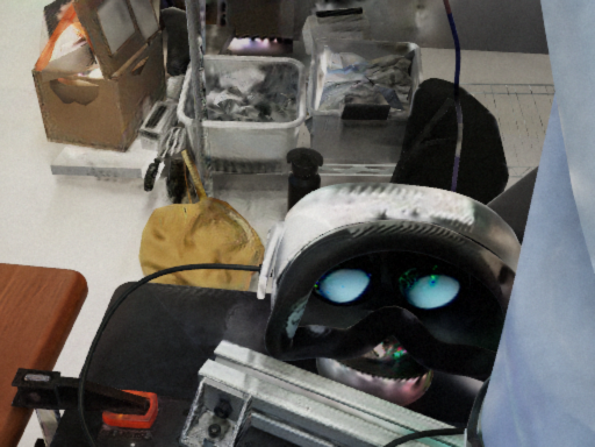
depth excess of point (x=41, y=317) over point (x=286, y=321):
149 mm
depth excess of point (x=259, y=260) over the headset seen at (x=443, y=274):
1235 mm
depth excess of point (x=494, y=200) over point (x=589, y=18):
1067 mm
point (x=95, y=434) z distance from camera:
597 mm
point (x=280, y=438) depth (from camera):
584 mm
